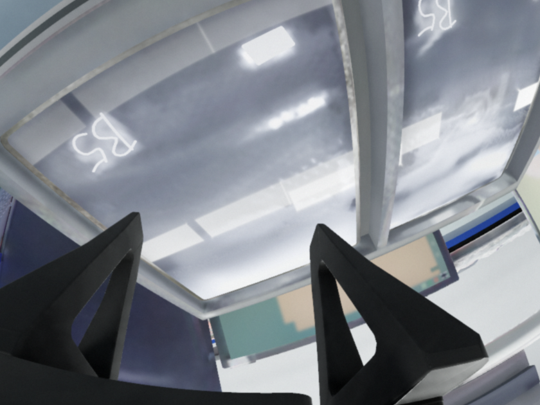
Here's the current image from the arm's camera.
how far is pixel [463, 78] off the gripper centerline, left or right, in centimetres? Best guess: 14.9 centimeters to the right.
how far is pixel [29, 166] off the gripper centerline, left or right, in centimetres? Best guess: 10.7 centimeters to the left.
In the direction the fingers point, how far is pixel [463, 78] ahead of the jaws, in centimetres? Roughly 8.6 centimeters.
From where this photo was taken, how far away is pixel [29, 166], in centimetres? I'd say 14.8 centimeters.
